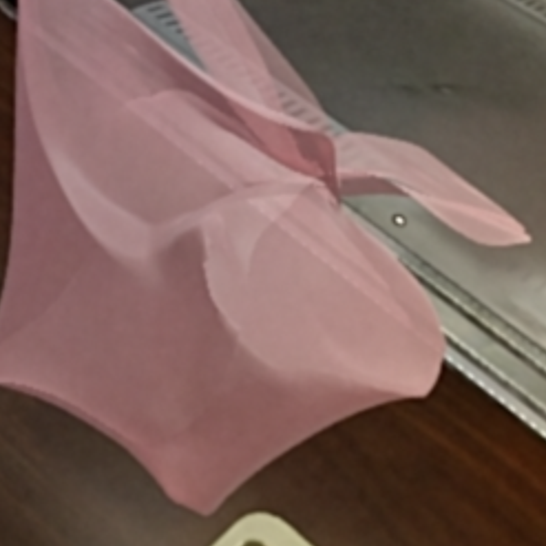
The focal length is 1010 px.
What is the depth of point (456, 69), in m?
0.853
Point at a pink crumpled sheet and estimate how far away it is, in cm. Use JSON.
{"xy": [273, 321], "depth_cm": 40.3}
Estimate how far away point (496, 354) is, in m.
0.605
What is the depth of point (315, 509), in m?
0.496
